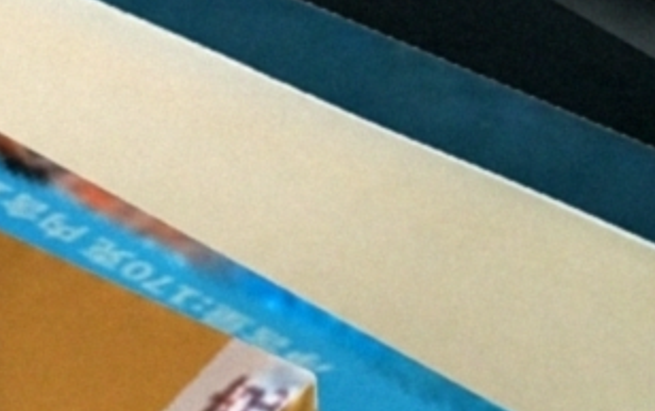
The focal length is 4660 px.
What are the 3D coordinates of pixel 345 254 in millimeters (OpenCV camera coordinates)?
(3, 7, 651)

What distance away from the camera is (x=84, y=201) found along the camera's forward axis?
590 mm

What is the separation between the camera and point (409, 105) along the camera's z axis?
684 millimetres

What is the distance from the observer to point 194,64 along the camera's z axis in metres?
0.69

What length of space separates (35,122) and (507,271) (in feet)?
0.26

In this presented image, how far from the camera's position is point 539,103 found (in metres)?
0.68

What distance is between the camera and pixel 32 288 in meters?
0.51

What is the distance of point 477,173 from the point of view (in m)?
0.66

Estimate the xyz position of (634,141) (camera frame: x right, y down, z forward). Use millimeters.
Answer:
(44, -9, 674)

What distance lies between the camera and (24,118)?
26.81 inches

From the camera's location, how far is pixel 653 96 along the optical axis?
69.5 cm

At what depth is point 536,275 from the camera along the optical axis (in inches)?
25.33

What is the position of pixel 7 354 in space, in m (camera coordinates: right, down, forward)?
(-0.034, 0.016, 0.497)
